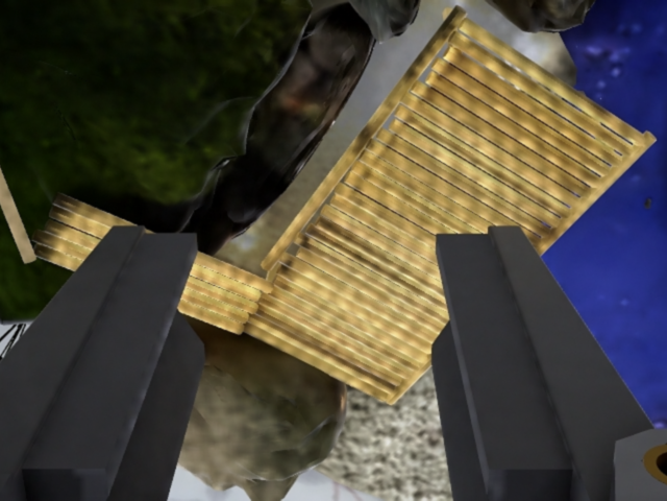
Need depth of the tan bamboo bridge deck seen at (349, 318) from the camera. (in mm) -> 241
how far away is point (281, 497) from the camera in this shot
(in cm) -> 25.2
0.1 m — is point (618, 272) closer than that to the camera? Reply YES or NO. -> NO
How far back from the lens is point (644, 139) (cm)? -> 21.1
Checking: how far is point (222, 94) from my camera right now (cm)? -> 20.7
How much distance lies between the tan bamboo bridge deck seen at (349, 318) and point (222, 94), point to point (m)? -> 0.068
